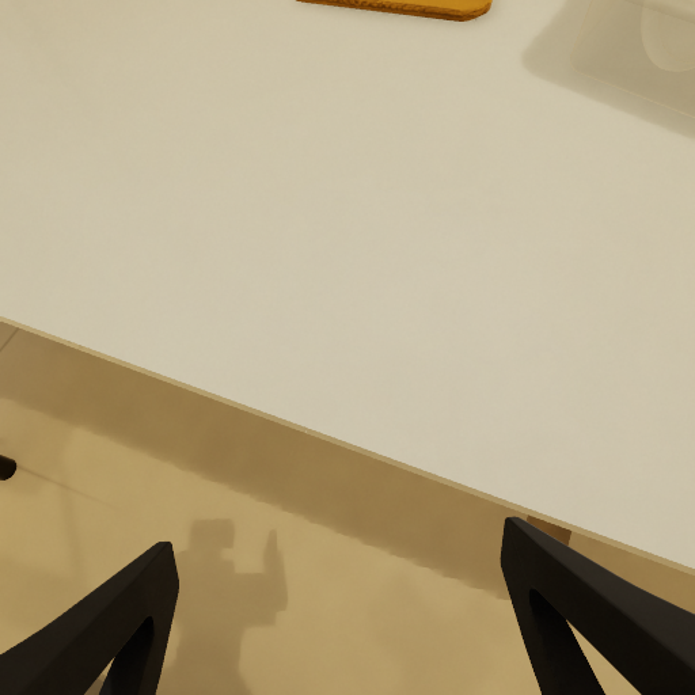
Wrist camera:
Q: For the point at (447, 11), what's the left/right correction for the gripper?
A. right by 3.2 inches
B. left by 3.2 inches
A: A
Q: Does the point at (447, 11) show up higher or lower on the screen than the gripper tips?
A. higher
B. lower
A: A
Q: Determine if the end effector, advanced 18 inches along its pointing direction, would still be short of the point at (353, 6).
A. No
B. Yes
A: A
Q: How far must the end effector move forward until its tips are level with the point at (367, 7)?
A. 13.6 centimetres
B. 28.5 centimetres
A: B
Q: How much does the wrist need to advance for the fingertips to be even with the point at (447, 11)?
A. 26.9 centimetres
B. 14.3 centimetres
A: A
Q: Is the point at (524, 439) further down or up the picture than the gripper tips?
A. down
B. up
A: B
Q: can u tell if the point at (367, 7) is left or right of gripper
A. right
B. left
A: A
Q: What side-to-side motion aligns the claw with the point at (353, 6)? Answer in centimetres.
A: right by 2.0 centimetres
